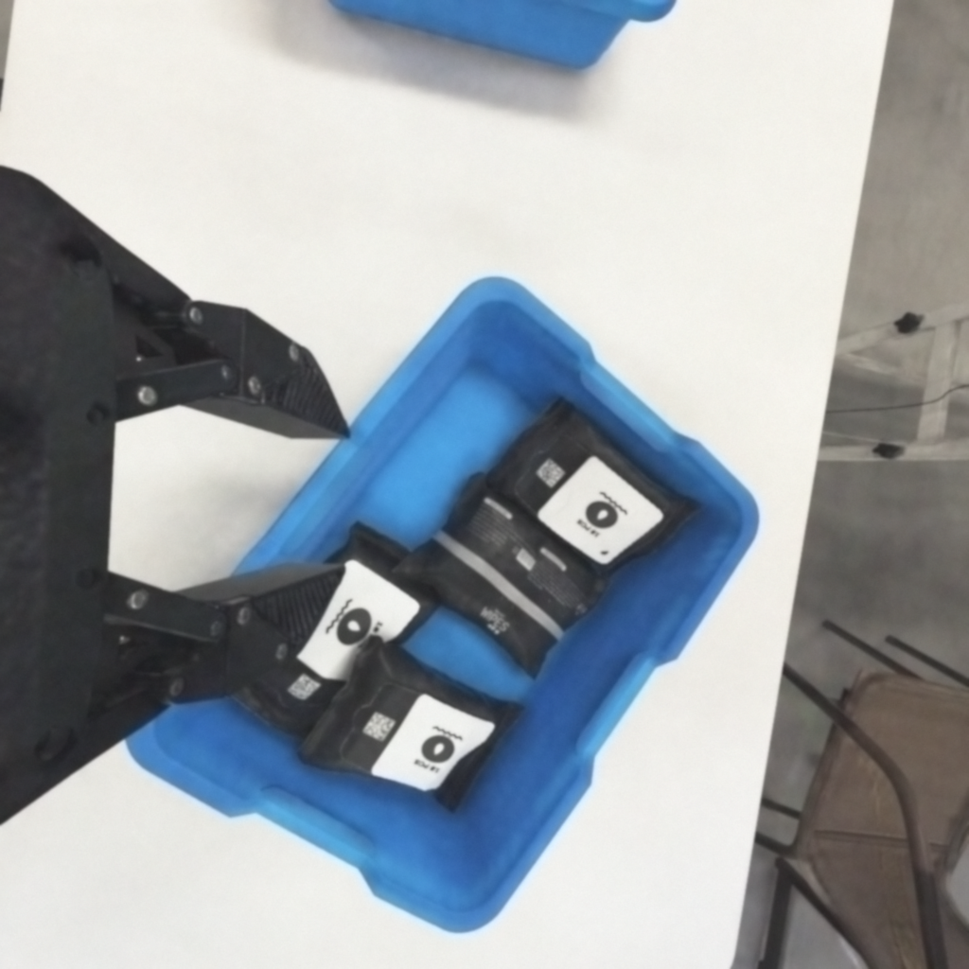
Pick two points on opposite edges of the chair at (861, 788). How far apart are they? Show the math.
Actual span ≈ 70.6 cm
Opposite edges: (861, 639), (861, 958)
Span in pixels = 958 - 639 = 319 px
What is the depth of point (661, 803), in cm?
37.5
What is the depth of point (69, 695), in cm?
6.3
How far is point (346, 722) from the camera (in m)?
0.270
